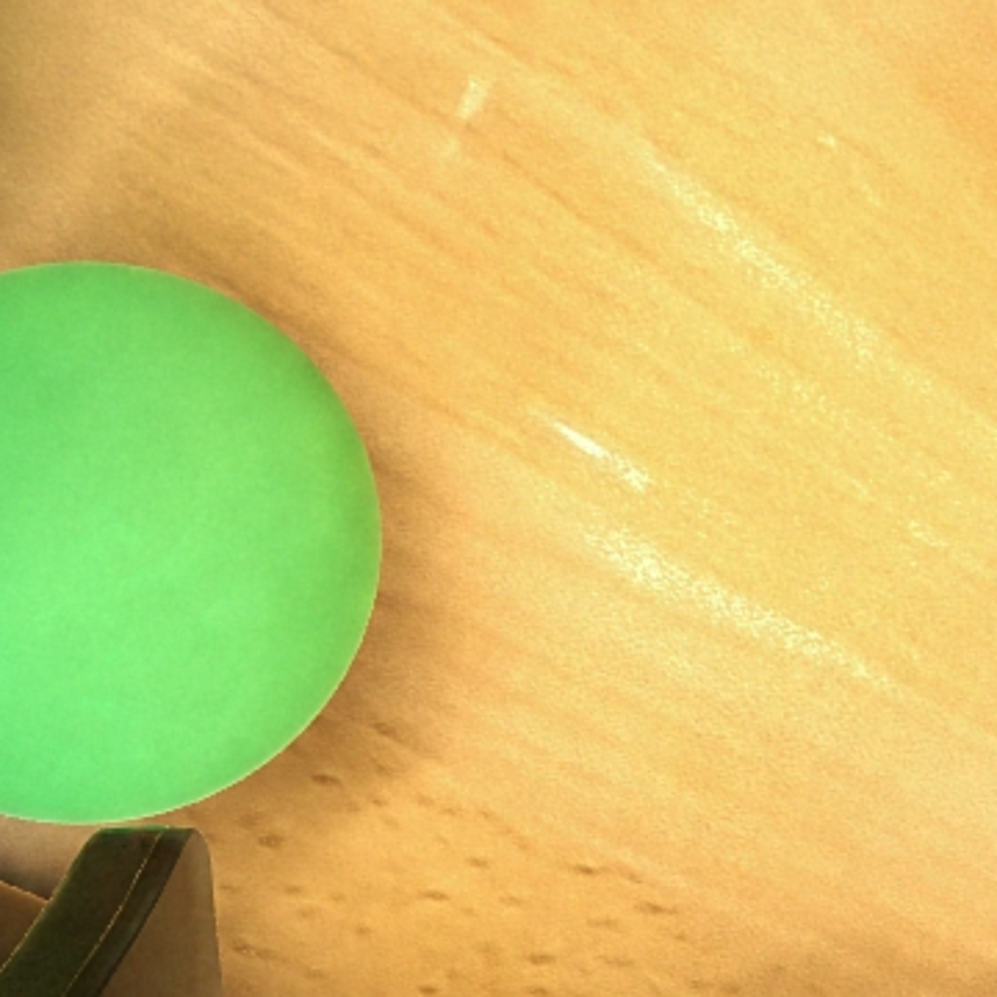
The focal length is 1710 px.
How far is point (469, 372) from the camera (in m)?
0.21
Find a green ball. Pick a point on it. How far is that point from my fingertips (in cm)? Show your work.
Where the fingertips would meet: at (765, 881), depth ≈ 12.9 cm
Green ball: at (23, 430), depth ≈ 15.8 cm
Forward = object depth - fingertip depth = 15.8 - 12.9 = 2.9 cm
Right of the fingertips ≈ -6.8 cm
Down from the fingertips ≈ -3.5 cm
Straight-line distance = sqrt(forward^2 + right^2 + down^2) = sqrt(2.9^2 + (-6.8)^2 + (-3.5)^2) = 8.2 cm
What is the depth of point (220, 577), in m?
0.16
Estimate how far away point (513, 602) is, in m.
0.22
